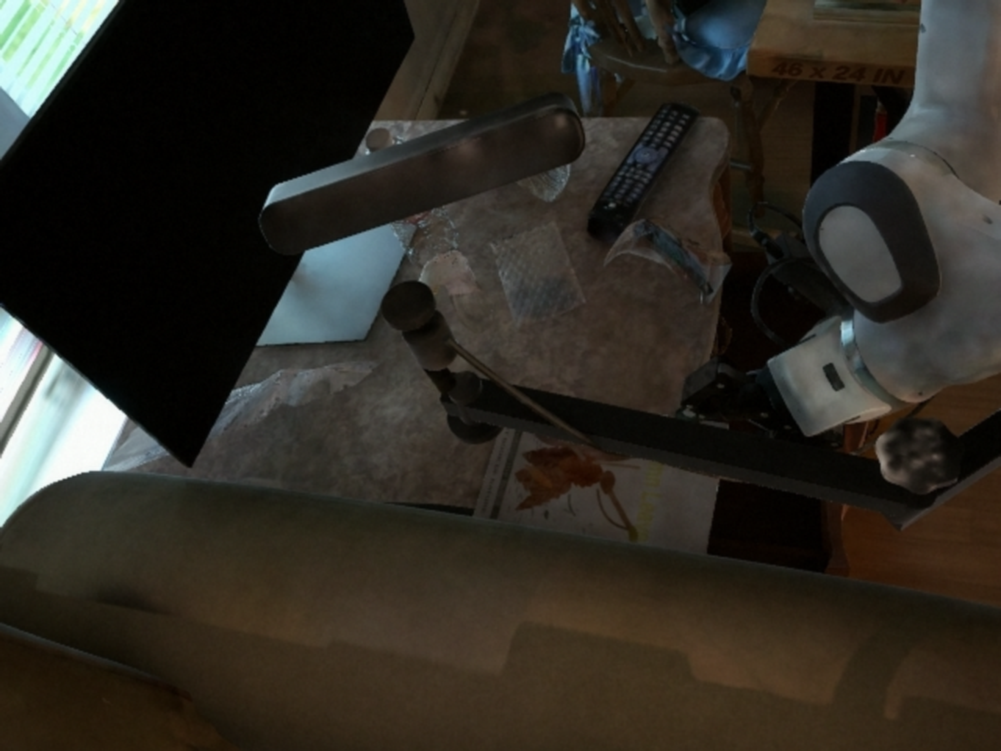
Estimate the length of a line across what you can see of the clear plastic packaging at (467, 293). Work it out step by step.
True size ≈ 9.6 cm
Edges: (433, 259), (494, 319)
Size in pixels = √((494 - 433)² + (319 - 259)²) = 86 px
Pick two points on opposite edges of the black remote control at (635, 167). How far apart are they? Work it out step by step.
True size ≈ 4.7 cm
Edges: (623, 159), (656, 181)
Size in pixels = √((656 - 623)² + (181 - 159)²) = 40 px
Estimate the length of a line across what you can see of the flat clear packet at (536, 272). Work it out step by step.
True size ≈ 8.2 cm
Edges: (502, 286), (570, 260)
Size in pixels = √((570 - 502)² + (286 - 260)²) = 73 px
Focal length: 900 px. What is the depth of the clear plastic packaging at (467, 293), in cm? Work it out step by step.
Depth = focal length × true size / size in pixels = 900 × 9.6 / 86 = 100.5 cm
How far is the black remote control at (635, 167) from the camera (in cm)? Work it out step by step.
Depth = focal length × true size / size in pixels = 900 × 4.7 / 40 = 105.8 cm
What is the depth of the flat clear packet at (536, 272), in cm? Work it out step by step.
Depth = focal length × true size / size in pixels = 900 × 8.2 / 73 = 101.1 cm
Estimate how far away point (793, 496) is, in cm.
106.2
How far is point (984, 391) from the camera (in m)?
1.411
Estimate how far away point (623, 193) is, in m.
1.033
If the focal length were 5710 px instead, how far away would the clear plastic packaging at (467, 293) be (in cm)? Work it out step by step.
Depth = focal length × true size / size in pixels = 5710 × 9.6 / 86 = 637.4 cm
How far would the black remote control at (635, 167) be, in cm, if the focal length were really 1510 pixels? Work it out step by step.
Depth = focal length × true size / size in pixels = 1510 × 4.7 / 40 = 177.4 cm
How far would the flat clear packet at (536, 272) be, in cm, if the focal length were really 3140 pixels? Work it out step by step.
Depth = focal length × true size / size in pixels = 3140 × 8.2 / 73 = 352.7 cm
